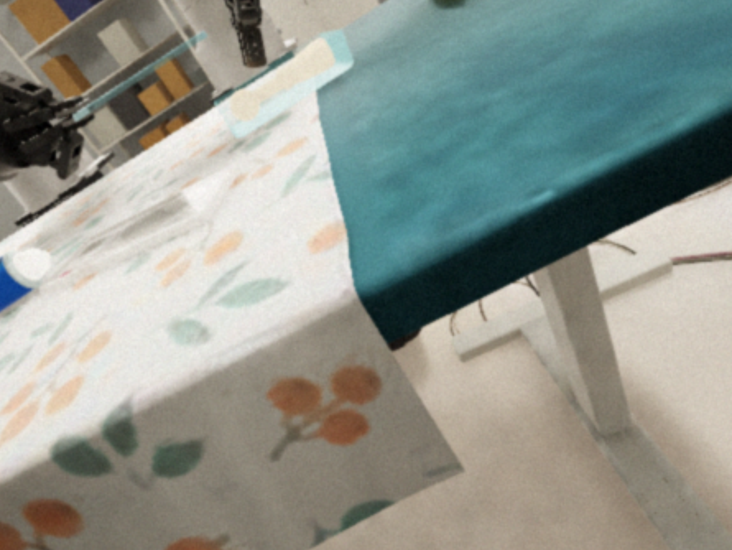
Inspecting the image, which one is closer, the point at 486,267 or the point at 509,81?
the point at 486,267

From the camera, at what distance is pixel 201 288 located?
0.223 metres

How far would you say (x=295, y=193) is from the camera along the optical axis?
0.864ft

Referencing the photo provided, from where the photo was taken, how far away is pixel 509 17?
33.8 centimetres

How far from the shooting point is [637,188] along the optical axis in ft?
0.523

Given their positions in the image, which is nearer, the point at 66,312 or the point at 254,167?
the point at 66,312

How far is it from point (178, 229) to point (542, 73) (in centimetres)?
23.5

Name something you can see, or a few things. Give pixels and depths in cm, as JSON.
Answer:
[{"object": "clear blue plastic box", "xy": [311, 71], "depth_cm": 44.6}]

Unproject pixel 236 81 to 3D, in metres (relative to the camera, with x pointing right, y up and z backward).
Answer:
(-0.231, 0.339, -0.799)

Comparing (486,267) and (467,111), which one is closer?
(486,267)

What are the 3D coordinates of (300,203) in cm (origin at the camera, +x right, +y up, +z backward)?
(-3.6, 3.9, -24.8)

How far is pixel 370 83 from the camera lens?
0.385 m

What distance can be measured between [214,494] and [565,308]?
512mm

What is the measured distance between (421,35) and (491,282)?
0.341m

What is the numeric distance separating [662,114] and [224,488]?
215 mm

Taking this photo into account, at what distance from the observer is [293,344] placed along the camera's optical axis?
0.165 meters

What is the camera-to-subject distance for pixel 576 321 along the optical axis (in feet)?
2.003

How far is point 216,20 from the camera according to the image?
2.469 feet
